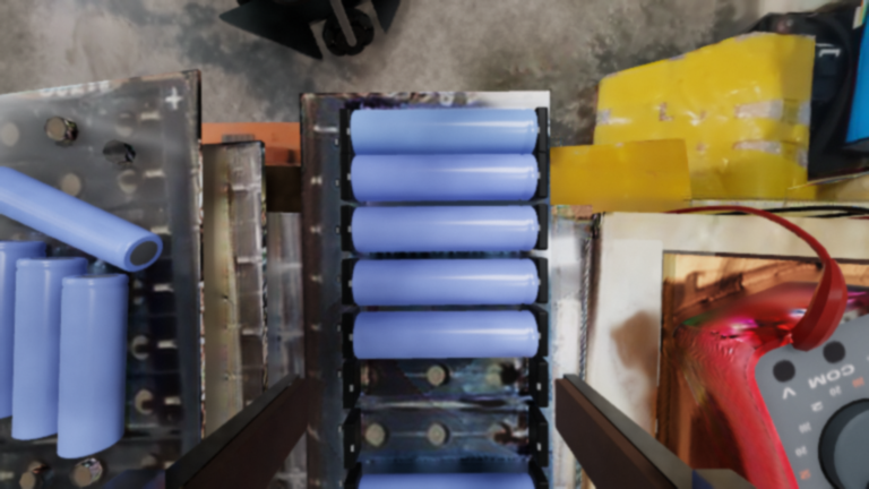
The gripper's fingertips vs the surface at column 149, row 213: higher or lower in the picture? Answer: In the picture, the gripper's fingertips appear lower than the surface at column 149, row 213.
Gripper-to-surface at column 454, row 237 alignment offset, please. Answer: Just 8 millimeters right and 50 millimeters up.
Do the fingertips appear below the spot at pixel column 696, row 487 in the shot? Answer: No.
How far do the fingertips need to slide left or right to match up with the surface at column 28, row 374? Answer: Around 155 millimeters left.
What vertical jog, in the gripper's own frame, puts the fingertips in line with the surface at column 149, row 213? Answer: Shift 61 millimeters up to line up.
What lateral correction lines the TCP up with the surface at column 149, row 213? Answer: Probably 124 millimeters left.
